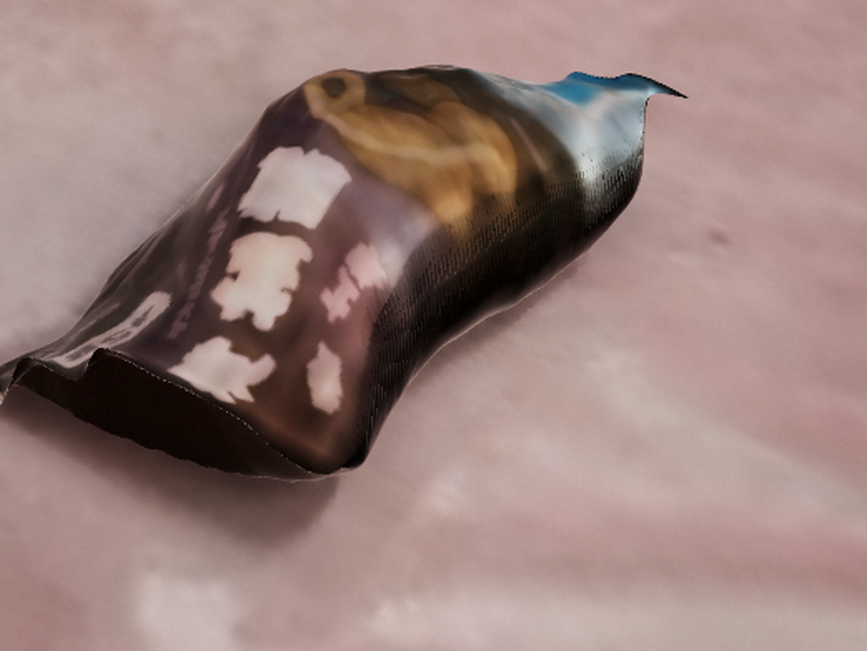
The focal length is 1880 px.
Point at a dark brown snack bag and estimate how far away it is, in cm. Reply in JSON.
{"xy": [363, 282], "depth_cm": 43.4}
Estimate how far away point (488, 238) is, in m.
0.459
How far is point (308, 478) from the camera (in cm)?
43.6
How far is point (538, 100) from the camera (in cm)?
48.9
